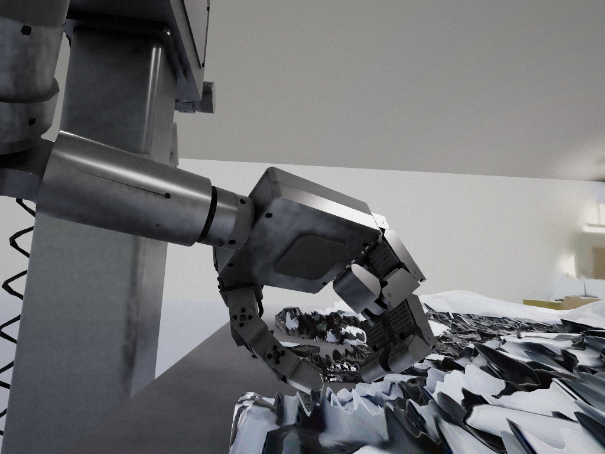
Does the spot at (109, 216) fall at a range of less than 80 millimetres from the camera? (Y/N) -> N
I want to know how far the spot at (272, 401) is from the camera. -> 291 millimetres
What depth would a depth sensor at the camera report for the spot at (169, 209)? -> 213 millimetres
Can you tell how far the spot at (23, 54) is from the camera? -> 146 millimetres
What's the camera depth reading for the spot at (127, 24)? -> 486 millimetres
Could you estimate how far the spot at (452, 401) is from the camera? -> 191 millimetres
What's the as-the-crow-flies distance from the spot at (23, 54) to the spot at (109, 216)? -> 87 millimetres
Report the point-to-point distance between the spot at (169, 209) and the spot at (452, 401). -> 196 millimetres
